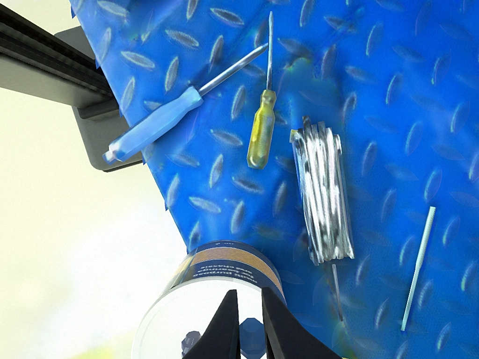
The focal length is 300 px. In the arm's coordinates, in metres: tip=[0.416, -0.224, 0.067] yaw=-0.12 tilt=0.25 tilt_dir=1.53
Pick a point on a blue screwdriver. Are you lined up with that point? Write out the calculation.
Blue screwdriver: pixel (166, 116)
Spot straight below the gripper: (245, 211)
Gap right in the picture ≈ -0.060 m
Gap up in the picture ≈ 0.086 m
Picture right, in the arm's axes = (cos(yaw), sin(yaw)) = (cos(-0.12), sin(-0.12)) = (0.993, -0.120)
Picture up, in the arm's axes = (-sin(yaw), cos(yaw)) = (0.120, 0.993)
Move = gap right · picture right + gap up · picture up = -0.060 · (0.993, -0.120) + 0.086 · (0.120, 0.993) = (-0.049, 0.093) m
Goal = tip + move = (0.416, -0.224) + (-0.049, 0.093) = (0.367, -0.131) m
Length of the move = √((-0.049)² + 0.093²) = 0.105 m
Lined up (within 0.02 m)? 0.105 ≥ 0.02, so no
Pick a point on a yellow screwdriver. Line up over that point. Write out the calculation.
Yellow screwdriver: pixel (262, 135)
Spot straight below the gripper: (245, 211)
Gap right in the picture ≈ 0.018 m
Gap up in the picture ≈ 0.066 m
Picture right, in the arm's axes = (cos(yaw), sin(yaw)) = (cos(-0.12), sin(-0.12)) = (0.993, -0.120)
Picture up, in the arm's axes = (-sin(yaw), cos(yaw)) = (0.120, 0.993)
Move = gap right · picture right + gap up · picture up = 0.018 · (0.993, -0.120) + 0.066 · (0.120, 0.993) = (0.026, 0.063) m
Goal = tip + move = (0.416, -0.224) + (0.026, 0.063) = (0.442, -0.161) m
Length of the move = √(0.026² + 0.063²) = 0.068 m
Lined up before the move (within 0.02 m)? 0.068 ≥ 0.02, so no
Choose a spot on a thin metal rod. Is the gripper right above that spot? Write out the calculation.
Thin metal rod: pixel (431, 214)
Spot straight below the gripper: (245, 211)
Gap right in the picture ≈ 0.164 m
Gap up in the picture ≈ -0.012 m
Picture right, in the arm's axes = (cos(yaw), sin(yaw)) = (cos(-0.12), sin(-0.12)) = (0.993, -0.120)
Picture up, in the arm's axes = (-sin(yaw), cos(yaw)) = (0.120, 0.993)
Move = gap right · picture right + gap up · picture up = 0.164 · (0.993, -0.120) + (-0.012) · (0.120, 0.993) = (0.161, -0.032) m
Goal = tip + move = (0.416, -0.224) + (0.161, -0.032) = (0.577, -0.256) m
Length of the move = √(0.161² + (-0.032)²) = 0.164 m
Lined up (within 0.02 m)? 0.164 ≥ 0.02, so no
